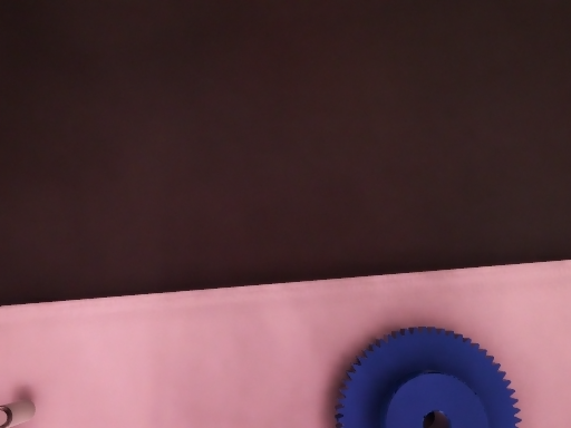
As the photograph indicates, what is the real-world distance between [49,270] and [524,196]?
0.608 ft

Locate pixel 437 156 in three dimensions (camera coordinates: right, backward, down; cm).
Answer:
(6.0, -23.7, -2.3)

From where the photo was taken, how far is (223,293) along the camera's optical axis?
221 mm

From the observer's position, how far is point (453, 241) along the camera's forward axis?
0.756 feet

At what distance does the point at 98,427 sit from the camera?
0.698 feet

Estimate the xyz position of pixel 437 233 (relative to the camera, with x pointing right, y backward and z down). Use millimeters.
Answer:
(59, -231, 8)

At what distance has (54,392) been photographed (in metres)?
0.21

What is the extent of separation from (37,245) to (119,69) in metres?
0.08

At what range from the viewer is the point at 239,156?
237 millimetres

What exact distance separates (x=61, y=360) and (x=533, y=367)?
170 mm

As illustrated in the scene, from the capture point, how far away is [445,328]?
21.8cm

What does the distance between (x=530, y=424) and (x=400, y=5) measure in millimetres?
170

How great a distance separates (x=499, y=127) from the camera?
0.783 feet

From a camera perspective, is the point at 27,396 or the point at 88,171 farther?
the point at 88,171

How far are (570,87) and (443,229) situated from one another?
7.9cm

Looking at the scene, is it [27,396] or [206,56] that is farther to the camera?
[206,56]

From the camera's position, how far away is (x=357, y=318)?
0.22 meters

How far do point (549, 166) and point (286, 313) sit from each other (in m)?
0.12

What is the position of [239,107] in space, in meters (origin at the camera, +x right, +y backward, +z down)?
(-0.019, -0.241, -0.043)

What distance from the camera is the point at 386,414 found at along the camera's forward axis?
0.19 metres

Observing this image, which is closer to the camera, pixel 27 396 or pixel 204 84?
pixel 27 396
